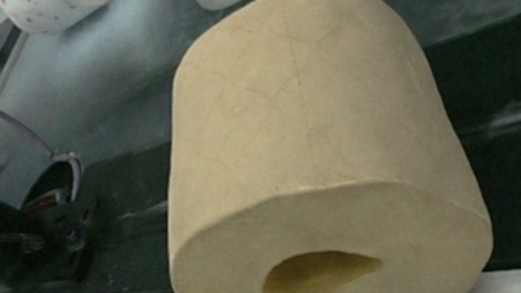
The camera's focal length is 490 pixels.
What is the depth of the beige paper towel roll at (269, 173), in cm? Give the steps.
Physical size ≈ 10.1 cm
Edges: (168, 202), (449, 122)
Size in pixels = √((449 − 168)² + (202 − 122)²) = 292 px
Distance from the camera = focal length × physical size / size in pixels = 490 × 10.1 / 292 = 16.9 cm
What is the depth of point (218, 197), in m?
0.155
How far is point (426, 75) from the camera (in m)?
0.187
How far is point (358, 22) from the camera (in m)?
0.188
